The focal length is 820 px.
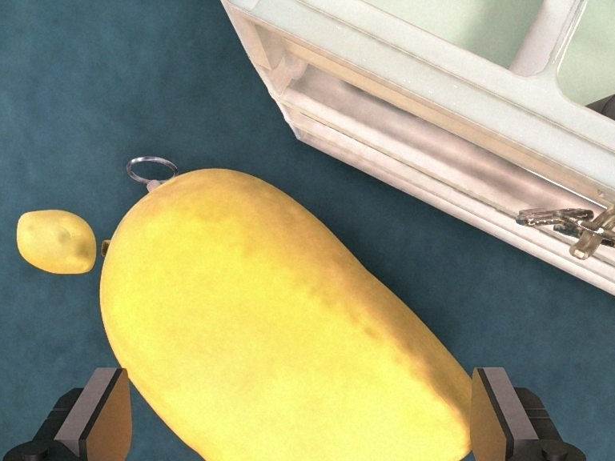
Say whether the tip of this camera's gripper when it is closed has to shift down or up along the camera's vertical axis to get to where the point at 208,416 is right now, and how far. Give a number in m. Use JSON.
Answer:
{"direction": "down", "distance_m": 0.029}

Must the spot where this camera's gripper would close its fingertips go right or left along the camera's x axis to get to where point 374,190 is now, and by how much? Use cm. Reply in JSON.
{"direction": "right", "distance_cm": 3.3}

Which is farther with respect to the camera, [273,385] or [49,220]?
[49,220]

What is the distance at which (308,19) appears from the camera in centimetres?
14.7

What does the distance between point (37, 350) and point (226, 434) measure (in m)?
0.13

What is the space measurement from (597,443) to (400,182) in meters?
0.16

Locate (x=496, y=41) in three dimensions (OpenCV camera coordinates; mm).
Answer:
(46, -46, 200)

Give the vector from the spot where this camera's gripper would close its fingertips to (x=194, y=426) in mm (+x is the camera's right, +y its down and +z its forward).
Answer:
(-42, 34, 106)

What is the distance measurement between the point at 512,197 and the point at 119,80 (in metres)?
0.22

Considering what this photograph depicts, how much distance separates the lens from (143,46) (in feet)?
1.28

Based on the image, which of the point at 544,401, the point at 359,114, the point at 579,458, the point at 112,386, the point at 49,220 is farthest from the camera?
the point at 544,401

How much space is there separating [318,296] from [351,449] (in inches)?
2.30

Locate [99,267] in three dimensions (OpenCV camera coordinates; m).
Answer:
(-0.100, 0.018, 0.397)

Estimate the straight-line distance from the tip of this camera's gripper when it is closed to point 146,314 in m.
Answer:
0.10

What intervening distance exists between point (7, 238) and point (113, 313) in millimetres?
118

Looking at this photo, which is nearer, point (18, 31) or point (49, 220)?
point (49, 220)

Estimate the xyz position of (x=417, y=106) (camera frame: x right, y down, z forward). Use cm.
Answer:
(2.6, -2.9, 19.1)

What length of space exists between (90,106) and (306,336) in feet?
0.56

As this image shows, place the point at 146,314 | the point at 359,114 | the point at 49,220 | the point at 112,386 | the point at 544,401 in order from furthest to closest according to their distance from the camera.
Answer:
the point at 544,401
the point at 49,220
the point at 146,314
the point at 359,114
the point at 112,386

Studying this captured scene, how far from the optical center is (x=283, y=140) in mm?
390

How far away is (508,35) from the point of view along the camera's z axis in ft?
0.66

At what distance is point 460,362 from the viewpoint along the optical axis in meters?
0.39

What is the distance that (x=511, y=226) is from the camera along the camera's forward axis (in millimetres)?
314

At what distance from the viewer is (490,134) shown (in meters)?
0.15

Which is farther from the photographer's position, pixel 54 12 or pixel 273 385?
pixel 54 12

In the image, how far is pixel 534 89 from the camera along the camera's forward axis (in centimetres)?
14.4

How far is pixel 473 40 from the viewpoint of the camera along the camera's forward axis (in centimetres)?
20.0
